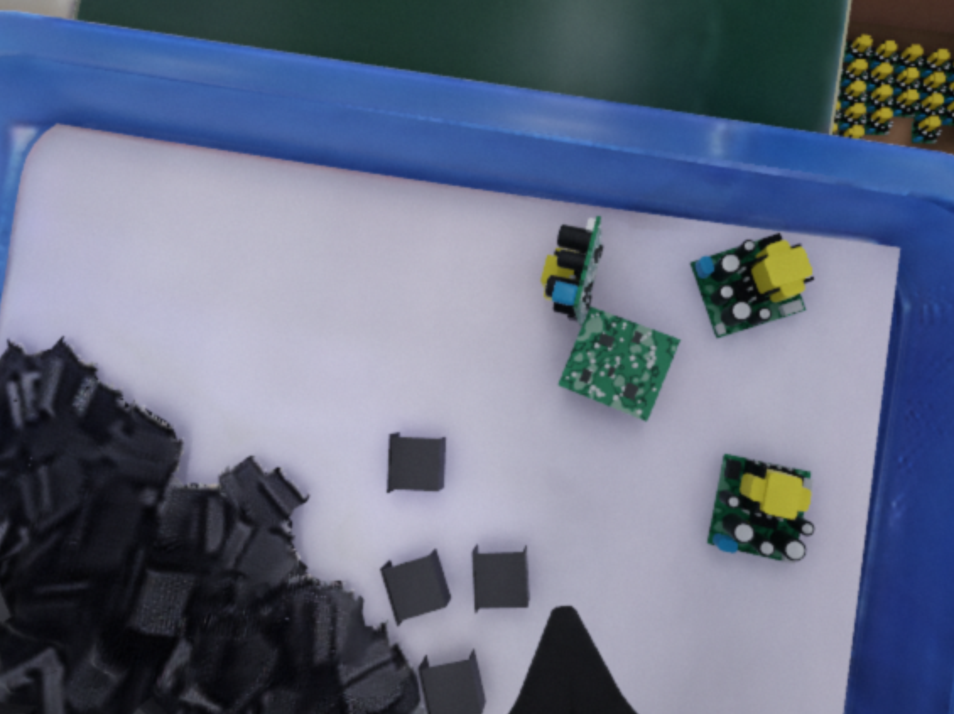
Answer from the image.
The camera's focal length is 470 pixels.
Input: How far from the camera would you say the green circuit board near (622, 382) is in centimeters? Just the number.
Output: 17.0
Input: Estimate the straight-line distance from the gripper tips to point (617, 454). [centimeters] Just the number.
Output: 9.4
Input: Give the straight-line distance between point (27, 485) and the tool tip. [centimeters] Just the number.
Output: 21.8
Input: Need the left-right offset of the green circuit board near (622, 382) wrt the fingertips. [centimeters]
Output: 2.4 right
